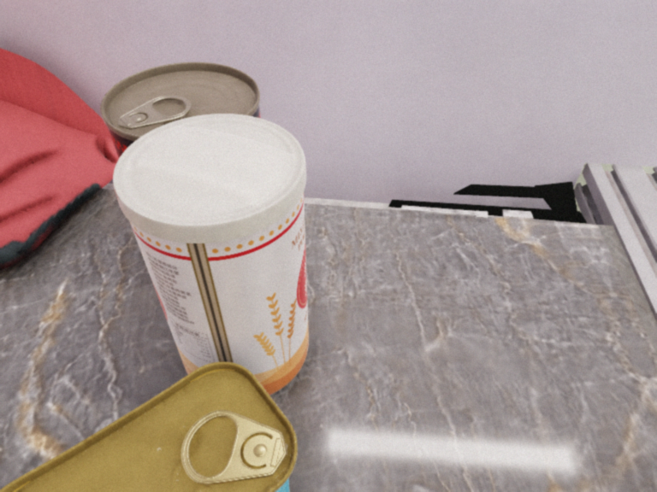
greater camera distance (pixel 632,213, pixel 247,93) ... pixel 632,213
pixel 315,134 distance from viewpoint ... 37.2 cm
pixel 440,301 depth value ... 27.8 cm
estimated depth of pixel 399,338 ... 26.1 cm
